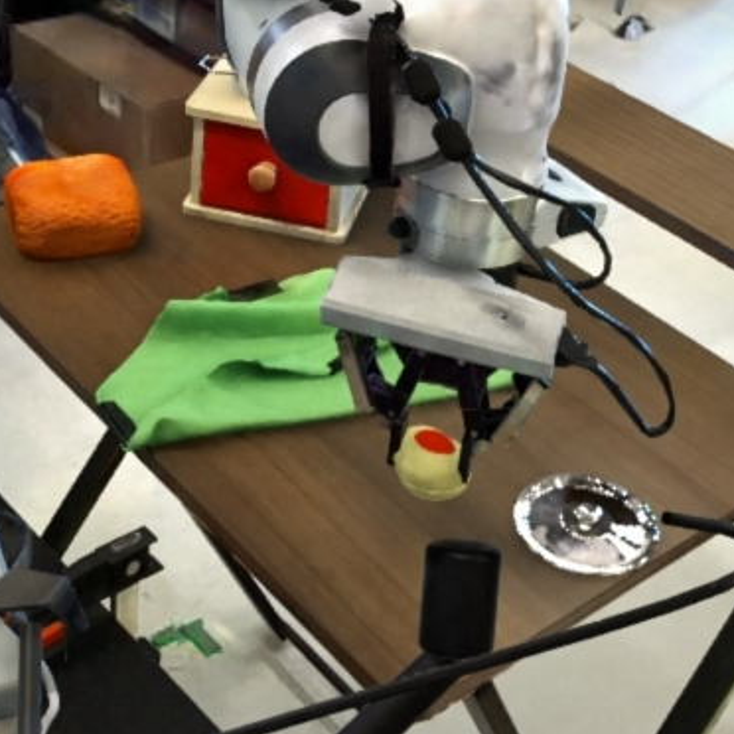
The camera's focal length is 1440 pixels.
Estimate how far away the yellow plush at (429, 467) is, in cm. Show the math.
Physical span ≈ 5.0 cm
Edges: (423, 426), (434, 501)
Span in the image = √((434 − 423)² + (501 − 426)²) = 76 px
Depth = focal length × physical span / span in the image = 1440 × 5.0 / 76 = 94.7 cm
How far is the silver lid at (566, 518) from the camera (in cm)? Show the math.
Physical span ≈ 9.9 cm
Edges: (515, 501), (654, 547)
Span in the image = √((654 − 515)² + (547 − 501)²) = 146 px
Depth = focal length × physical span / span in the image = 1440 × 9.9 / 146 = 97.6 cm
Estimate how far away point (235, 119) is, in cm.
122.1
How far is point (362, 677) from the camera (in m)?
0.848
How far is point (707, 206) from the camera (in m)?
1.142
